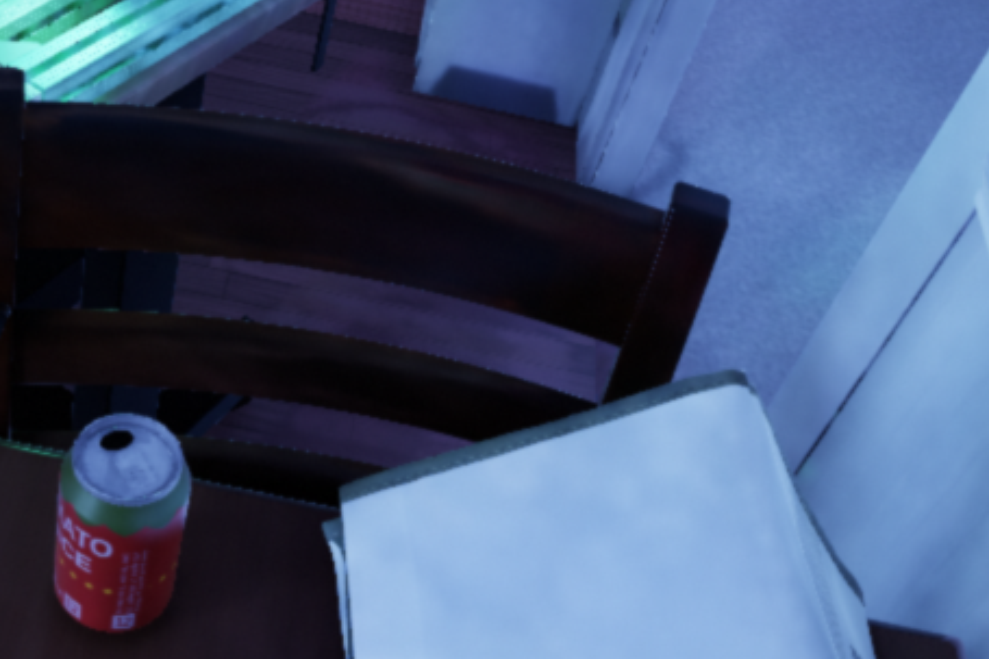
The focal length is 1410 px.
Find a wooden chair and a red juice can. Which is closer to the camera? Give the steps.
Wooden chair: pixel (198, 203), depth ≈ 80.9 cm
Red juice can: pixel (118, 546), depth ≈ 69.6 cm
Comparison: 69.6 < 80.9
Closer to the camera: red juice can
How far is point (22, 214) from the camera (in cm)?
79.8
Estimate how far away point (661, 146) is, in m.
2.419
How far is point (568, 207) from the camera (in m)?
0.796
